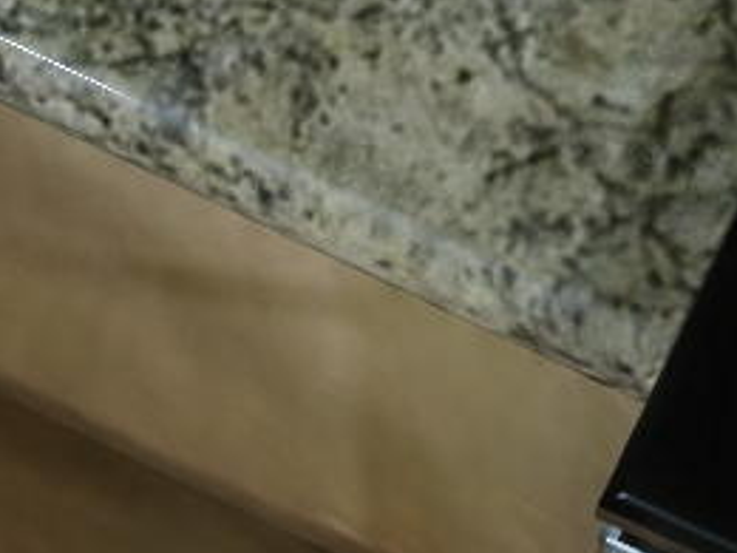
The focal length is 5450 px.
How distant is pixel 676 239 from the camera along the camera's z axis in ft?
5.460

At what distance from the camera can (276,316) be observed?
201.8cm

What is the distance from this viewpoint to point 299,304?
1979mm

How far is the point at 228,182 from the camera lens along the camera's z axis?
1678 mm

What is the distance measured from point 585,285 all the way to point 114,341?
23.10 inches

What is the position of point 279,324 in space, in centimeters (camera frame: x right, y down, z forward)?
(-3.3, 1.8, 203.1)

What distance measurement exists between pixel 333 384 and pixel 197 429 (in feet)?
0.808

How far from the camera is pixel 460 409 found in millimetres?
2023

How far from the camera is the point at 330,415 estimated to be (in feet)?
7.071

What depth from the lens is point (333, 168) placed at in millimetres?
1671

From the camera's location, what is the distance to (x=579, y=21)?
1.680 meters

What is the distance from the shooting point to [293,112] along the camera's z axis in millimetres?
1675

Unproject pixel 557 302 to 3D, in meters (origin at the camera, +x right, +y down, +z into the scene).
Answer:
(0.058, 0.008, 1.662)

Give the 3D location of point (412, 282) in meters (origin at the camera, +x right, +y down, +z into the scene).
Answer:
(0.014, 0.002, 1.676)
